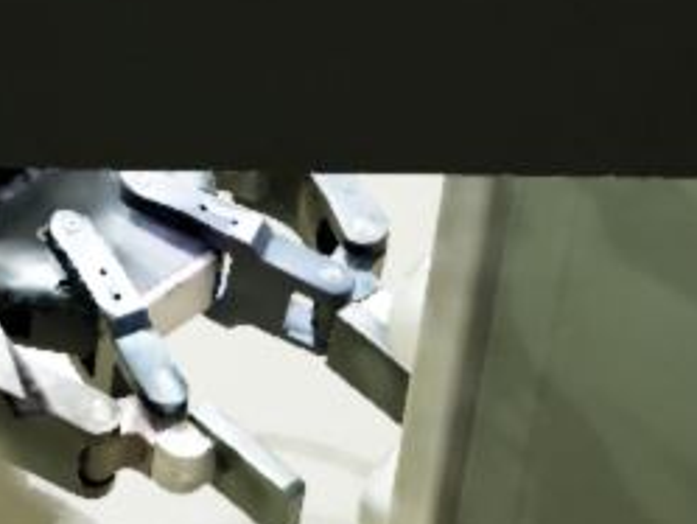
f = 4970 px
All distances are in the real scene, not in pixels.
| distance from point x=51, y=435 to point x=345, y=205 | 0.11 m |
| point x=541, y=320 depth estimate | 1.13 m |
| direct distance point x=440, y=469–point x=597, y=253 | 0.09 m |
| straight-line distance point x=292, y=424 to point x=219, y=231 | 0.12 m |
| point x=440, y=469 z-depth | 1.18 m |
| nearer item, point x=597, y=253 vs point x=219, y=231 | point x=597, y=253 |
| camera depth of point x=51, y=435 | 1.27 m |
